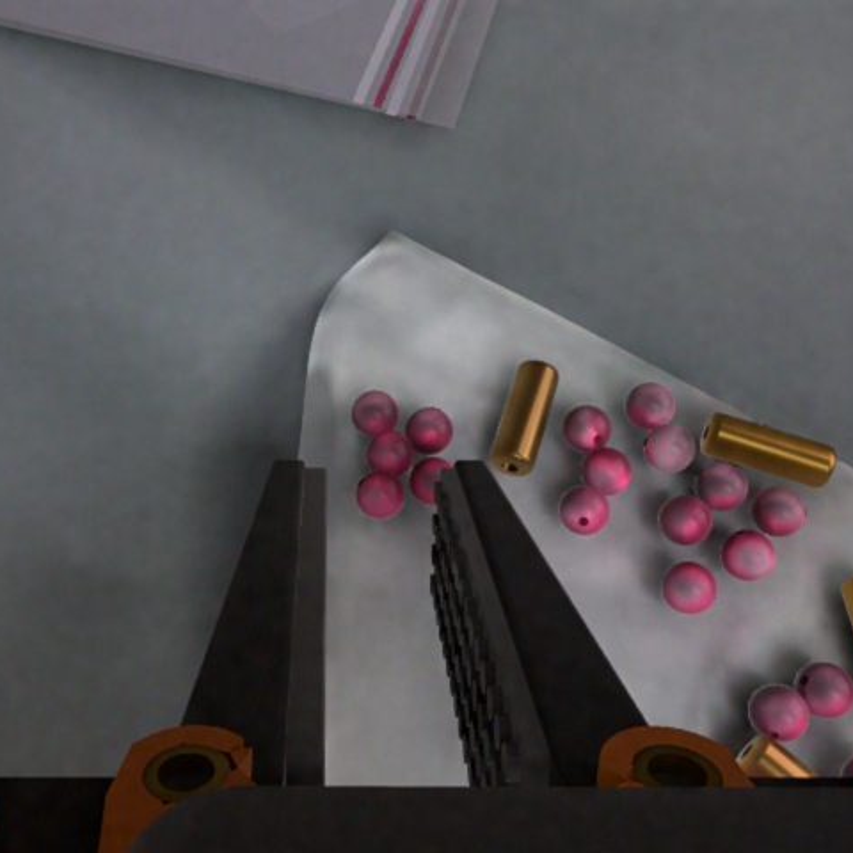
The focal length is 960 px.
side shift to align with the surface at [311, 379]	left by 1.0 cm
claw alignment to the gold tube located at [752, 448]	right by 6.0 cm; up by 0.6 cm
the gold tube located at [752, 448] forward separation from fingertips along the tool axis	1.9 cm
